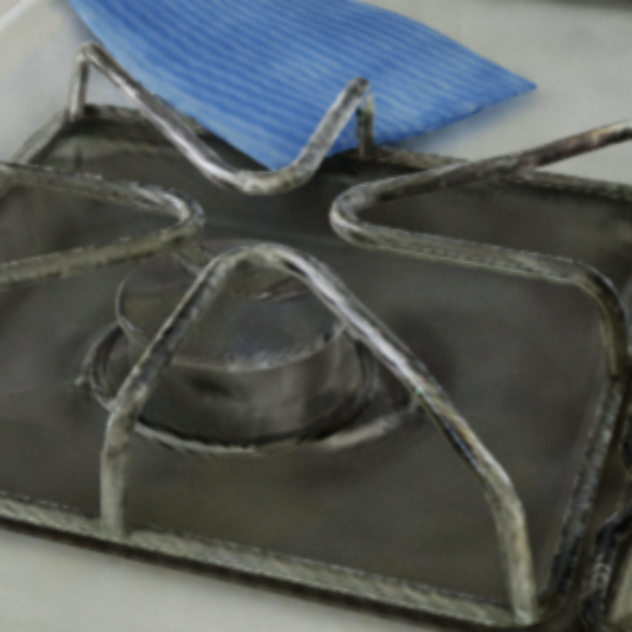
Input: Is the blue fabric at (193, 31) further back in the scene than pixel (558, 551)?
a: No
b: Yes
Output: b: Yes
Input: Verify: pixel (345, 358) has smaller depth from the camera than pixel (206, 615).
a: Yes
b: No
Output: b: No
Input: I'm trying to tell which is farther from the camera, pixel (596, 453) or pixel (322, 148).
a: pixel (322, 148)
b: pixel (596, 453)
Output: a: pixel (322, 148)
